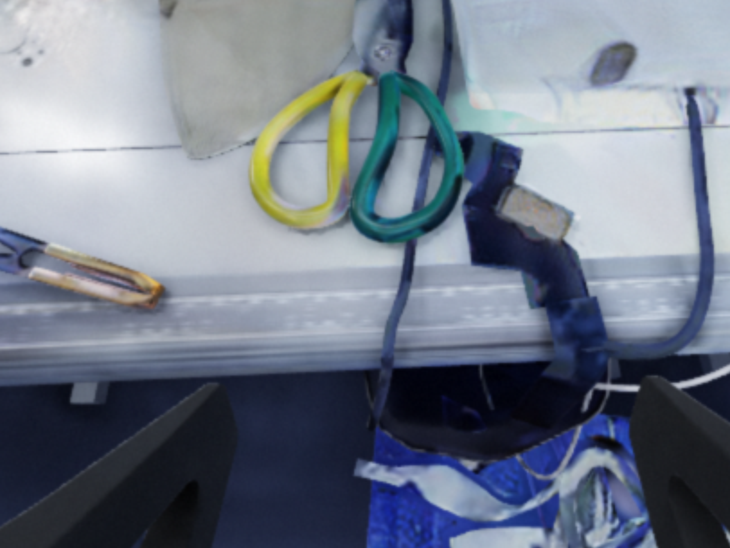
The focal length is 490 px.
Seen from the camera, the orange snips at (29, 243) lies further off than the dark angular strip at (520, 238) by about 0.038 metres.
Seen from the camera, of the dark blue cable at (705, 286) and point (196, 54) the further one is point (196, 54).
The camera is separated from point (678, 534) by 0.068 metres.
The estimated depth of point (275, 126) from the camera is 0.286 metres.
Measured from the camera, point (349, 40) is 0.309 metres away.
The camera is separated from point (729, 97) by 0.260 metres.
